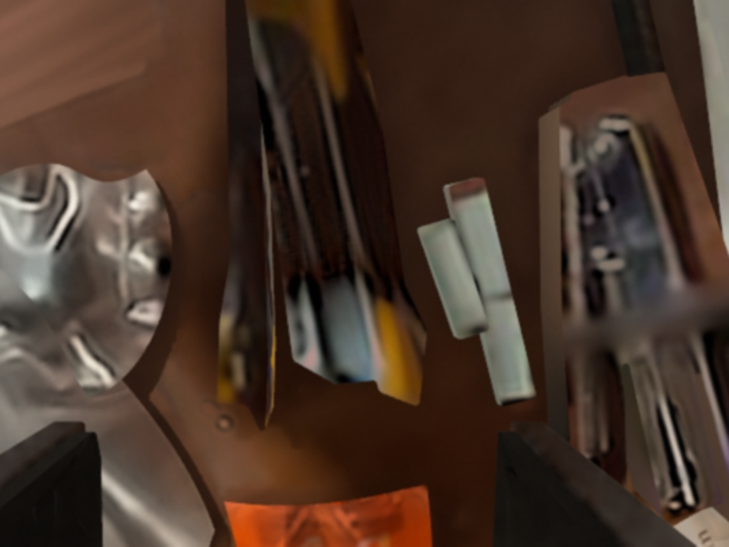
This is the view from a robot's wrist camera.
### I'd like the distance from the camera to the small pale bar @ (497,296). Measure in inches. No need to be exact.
Approximately 5 inches

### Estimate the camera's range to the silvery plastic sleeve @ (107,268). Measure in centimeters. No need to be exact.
Approximately 11 centimeters

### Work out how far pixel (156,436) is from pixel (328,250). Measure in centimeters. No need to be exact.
Approximately 6 centimeters

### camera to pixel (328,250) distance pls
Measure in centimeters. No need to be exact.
Approximately 11 centimeters

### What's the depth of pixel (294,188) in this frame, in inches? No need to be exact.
Approximately 4 inches

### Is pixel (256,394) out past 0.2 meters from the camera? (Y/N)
N

